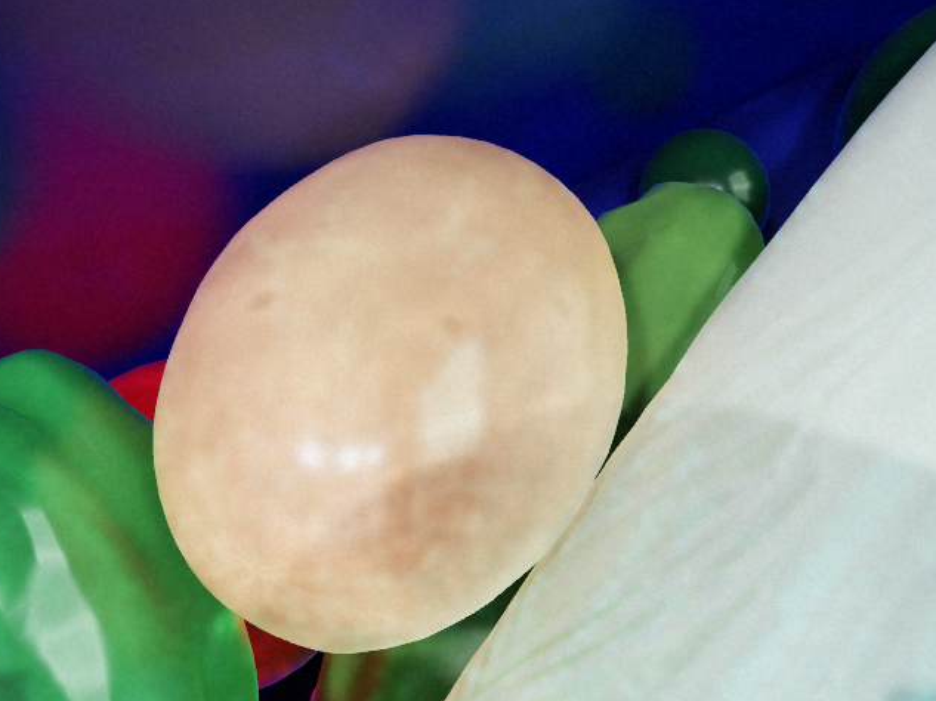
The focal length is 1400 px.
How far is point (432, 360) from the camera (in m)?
0.152
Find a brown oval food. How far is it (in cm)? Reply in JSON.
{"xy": [438, 426], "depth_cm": 15.1}
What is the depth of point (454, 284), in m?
0.157
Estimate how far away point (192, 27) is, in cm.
14.5
